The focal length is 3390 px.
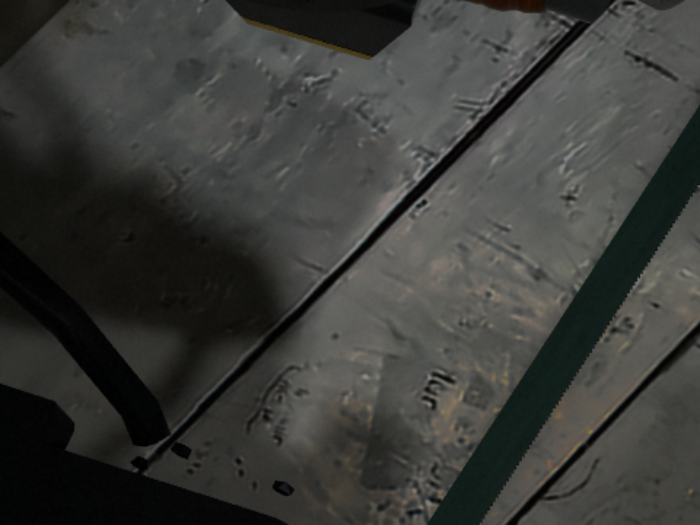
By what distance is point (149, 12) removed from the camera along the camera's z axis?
1.003 metres

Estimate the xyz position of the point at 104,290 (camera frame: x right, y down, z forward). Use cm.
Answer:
(-7.0, 0.8, 97.2)

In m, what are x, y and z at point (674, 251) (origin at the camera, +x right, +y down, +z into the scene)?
(0.093, -0.003, 0.968)

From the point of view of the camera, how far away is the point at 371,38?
84.1 centimetres

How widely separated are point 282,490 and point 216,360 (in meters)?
0.429

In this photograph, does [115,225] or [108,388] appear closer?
[108,388]

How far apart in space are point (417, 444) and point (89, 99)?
14.4 centimetres

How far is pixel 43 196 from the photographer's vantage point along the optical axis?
0.983m

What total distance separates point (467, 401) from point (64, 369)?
0.377 feet

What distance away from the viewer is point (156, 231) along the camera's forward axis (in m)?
0.978

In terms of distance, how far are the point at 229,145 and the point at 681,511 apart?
0.170 m

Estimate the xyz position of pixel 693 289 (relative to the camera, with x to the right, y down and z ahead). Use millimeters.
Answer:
(98, 8, 964)

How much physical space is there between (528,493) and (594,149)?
106mm

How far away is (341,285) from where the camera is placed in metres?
0.969

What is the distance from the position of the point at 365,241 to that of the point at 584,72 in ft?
0.271

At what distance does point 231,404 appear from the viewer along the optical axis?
95.8cm

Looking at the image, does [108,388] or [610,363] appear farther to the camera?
[610,363]

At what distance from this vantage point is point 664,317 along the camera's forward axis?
961 millimetres

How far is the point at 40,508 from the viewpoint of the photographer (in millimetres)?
526

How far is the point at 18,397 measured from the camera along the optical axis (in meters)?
0.537

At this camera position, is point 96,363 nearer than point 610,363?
Yes
